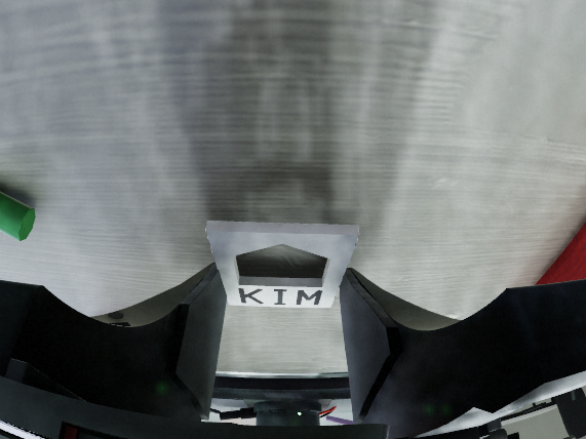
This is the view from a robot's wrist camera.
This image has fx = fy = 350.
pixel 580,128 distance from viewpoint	9.3cm
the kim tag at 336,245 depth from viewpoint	11.4cm
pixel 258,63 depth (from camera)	8.2cm
